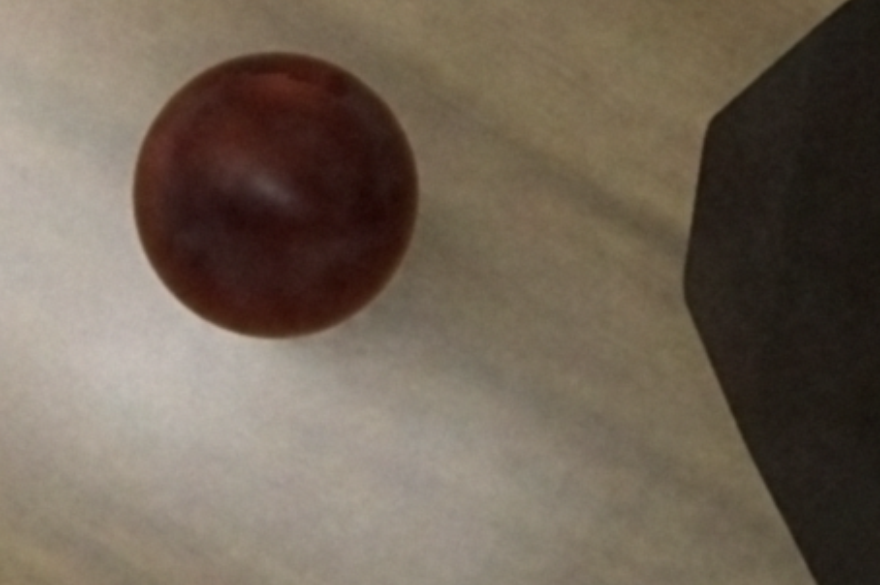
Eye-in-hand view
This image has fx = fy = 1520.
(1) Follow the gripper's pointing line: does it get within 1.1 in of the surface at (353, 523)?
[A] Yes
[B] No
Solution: B
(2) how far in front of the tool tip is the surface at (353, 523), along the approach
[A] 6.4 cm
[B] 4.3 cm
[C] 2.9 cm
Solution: B
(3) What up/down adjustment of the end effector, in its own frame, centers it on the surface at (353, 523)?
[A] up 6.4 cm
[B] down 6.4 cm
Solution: B
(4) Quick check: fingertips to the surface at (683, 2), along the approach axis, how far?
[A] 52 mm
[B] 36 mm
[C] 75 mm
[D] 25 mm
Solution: C
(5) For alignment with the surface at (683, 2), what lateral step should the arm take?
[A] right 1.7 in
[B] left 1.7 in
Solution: A
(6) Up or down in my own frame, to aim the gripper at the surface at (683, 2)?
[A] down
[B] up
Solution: A
